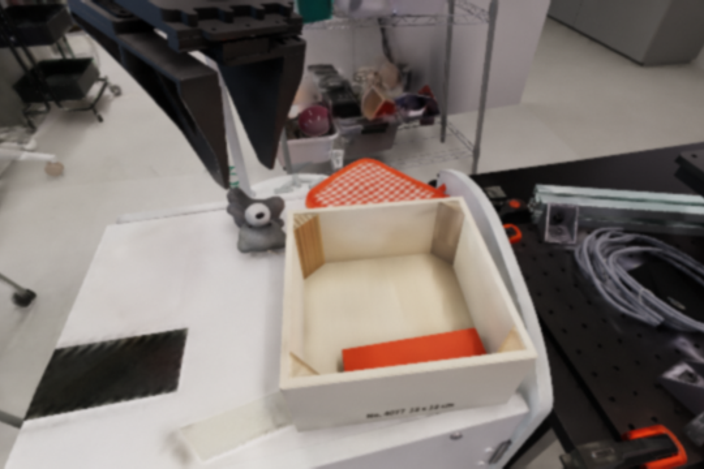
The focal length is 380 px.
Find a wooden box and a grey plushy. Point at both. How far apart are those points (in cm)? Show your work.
Wooden box: at (391, 269), depth ≈ 30.9 cm
Grey plushy: at (256, 229), depth ≈ 31.0 cm
Offset across the image ≈ 11.6 cm
Depth offset = 31.0 - 30.9 = 0.1 cm
Total distance = √(offset across the image² + depth offset²) = √(11.6² + 0.1²) = 11.6 cm
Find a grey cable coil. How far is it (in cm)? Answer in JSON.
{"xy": [657, 295], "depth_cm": 41.7}
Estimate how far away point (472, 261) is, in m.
0.265
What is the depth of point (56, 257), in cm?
141.7
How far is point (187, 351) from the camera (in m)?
0.261
